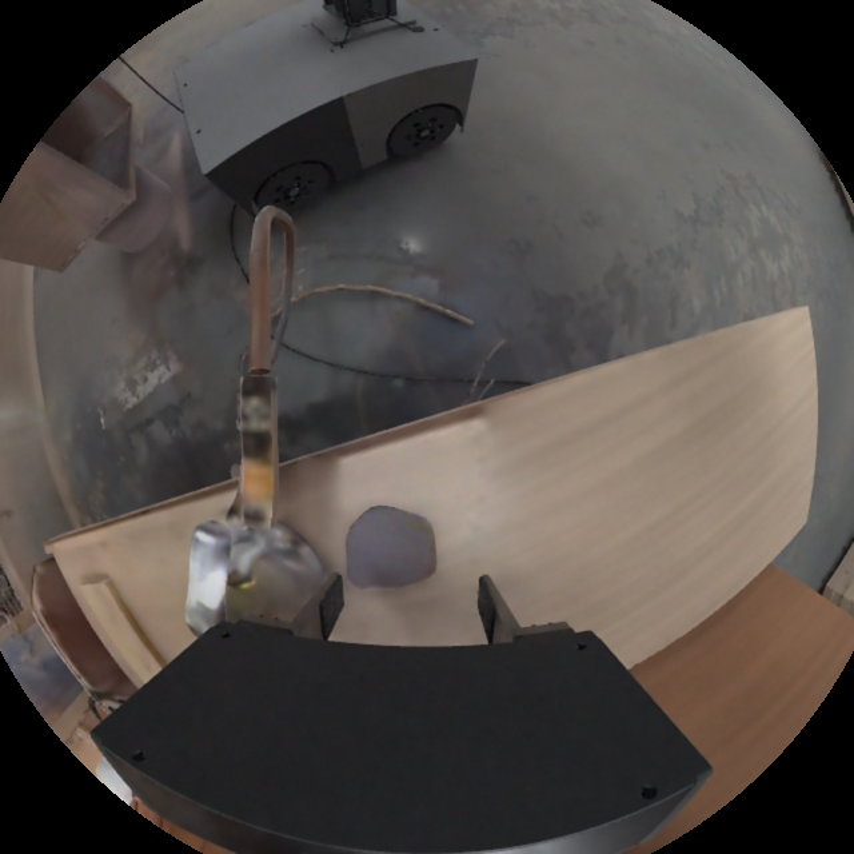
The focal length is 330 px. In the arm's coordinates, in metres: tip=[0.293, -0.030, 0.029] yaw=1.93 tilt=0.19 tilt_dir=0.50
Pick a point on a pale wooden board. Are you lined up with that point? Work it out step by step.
Pale wooden board: at (127, 645)
Going straight down, the gripper lands at: (411, 560)
Gap right in the image: about -0.391 m
Gap up in the image: about -0.195 m
Image right, in the arm's axes = (cos(yaw), sin(yaw)) = (cos(1.93), sin(1.93)) = (-0.352, 0.936)
Image up, in the arm's axes = (-sin(yaw), cos(yaw)) = (-0.936, -0.352)
Move = gap right * image right + gap up * image up = -0.391 * (-0.352, 0.936) + (-0.195) * (-0.936, -0.352) = (0.320, -0.297) m
Goal = tip + move = (0.293, -0.030) + (0.320, -0.297) = (0.613, -0.327) m
Length of the move = sqrt(0.320^2 + (-0.297)^2) = 0.437 m
Lined up (within 0.02 m)? 0.437 >= 0.02, so no
